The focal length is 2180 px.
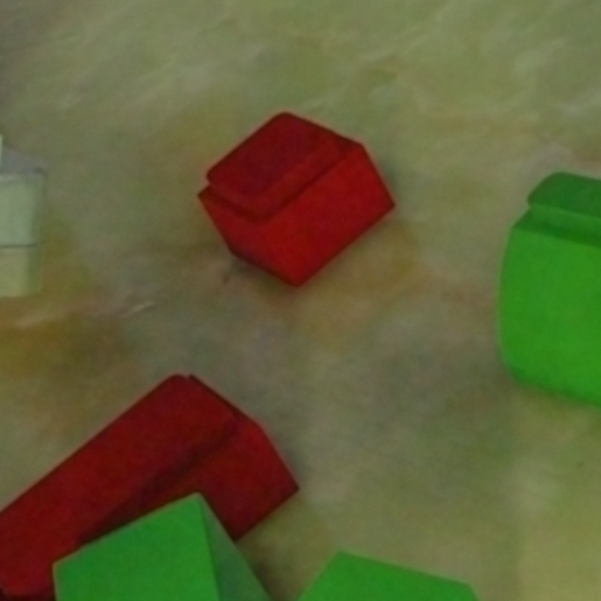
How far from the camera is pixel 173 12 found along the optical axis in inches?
25.97

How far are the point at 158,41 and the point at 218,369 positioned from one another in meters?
0.175

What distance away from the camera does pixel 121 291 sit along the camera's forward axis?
549 millimetres

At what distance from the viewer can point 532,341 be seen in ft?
1.430

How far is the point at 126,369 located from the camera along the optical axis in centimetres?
52.0

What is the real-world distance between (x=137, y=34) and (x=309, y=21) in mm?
69

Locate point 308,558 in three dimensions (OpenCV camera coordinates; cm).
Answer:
(0.2, 5.2, 43.6)

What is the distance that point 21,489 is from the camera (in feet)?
1.643

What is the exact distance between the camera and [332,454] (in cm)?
45.8

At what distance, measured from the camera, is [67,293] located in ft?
1.838

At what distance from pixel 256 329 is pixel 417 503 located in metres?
0.088

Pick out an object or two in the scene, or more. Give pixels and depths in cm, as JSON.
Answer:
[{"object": "small red toy brick", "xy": [286, 200], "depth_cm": 50.6}]

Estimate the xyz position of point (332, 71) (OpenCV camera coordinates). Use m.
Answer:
(0.008, -0.061, 0.586)

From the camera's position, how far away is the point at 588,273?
16.61 inches

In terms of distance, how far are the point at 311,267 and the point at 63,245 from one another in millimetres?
95
